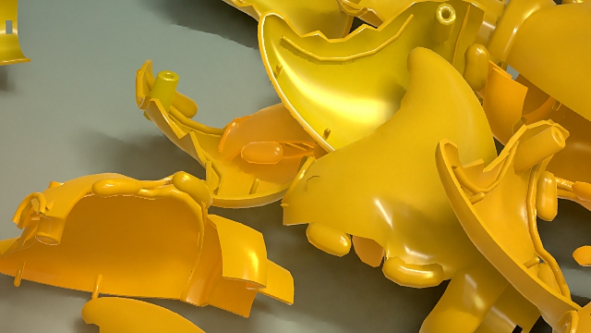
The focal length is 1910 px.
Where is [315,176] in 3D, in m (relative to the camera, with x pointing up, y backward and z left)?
(-0.002, -0.456, -0.005)

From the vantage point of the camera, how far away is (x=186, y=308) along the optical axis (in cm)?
47.9

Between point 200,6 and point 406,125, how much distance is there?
13.1 centimetres

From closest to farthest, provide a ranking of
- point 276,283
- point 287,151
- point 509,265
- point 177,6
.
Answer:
point 509,265 → point 276,283 → point 287,151 → point 177,6

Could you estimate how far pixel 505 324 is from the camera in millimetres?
449

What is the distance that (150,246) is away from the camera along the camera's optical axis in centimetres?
47.1

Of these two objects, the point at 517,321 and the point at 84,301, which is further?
the point at 84,301

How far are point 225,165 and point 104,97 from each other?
60mm

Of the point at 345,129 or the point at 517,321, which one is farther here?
the point at 345,129

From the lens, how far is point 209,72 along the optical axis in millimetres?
550

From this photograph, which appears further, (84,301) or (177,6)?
(177,6)

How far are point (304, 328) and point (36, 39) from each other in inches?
5.65

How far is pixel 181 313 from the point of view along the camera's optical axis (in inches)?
18.80

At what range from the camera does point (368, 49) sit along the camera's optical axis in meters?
0.483

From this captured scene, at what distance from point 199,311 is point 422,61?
0.274ft

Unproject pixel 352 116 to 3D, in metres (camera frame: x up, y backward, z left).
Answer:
(0.013, -0.483, -0.014)

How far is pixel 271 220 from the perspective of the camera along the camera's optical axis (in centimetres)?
50.2

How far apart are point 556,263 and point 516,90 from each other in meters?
0.045

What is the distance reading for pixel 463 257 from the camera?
0.445 meters

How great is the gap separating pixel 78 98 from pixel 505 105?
13.0 cm

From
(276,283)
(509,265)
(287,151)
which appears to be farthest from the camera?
(287,151)

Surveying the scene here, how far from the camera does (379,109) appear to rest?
486 millimetres

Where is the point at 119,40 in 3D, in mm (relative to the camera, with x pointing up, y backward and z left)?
(37, -562, 52)
